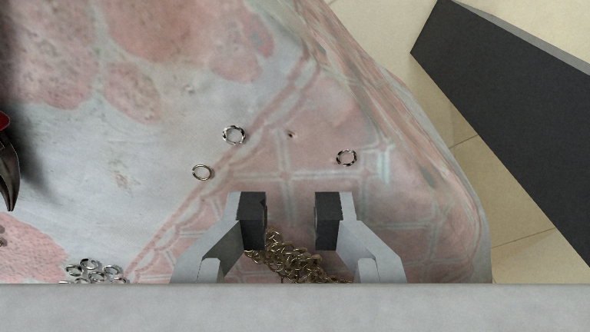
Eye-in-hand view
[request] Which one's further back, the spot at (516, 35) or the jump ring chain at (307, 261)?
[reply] The more distant is the spot at (516, 35).
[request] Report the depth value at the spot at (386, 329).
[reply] I'd say 7.9cm.
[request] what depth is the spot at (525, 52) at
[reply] 47.7cm from the camera.
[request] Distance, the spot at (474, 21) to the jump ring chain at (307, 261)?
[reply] I'd say 62.6cm.
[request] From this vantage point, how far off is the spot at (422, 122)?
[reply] It's about 26.4cm away.
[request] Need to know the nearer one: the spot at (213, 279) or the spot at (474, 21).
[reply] The spot at (213, 279), I think.
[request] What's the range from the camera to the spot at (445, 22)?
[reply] Its depth is about 70.7cm.
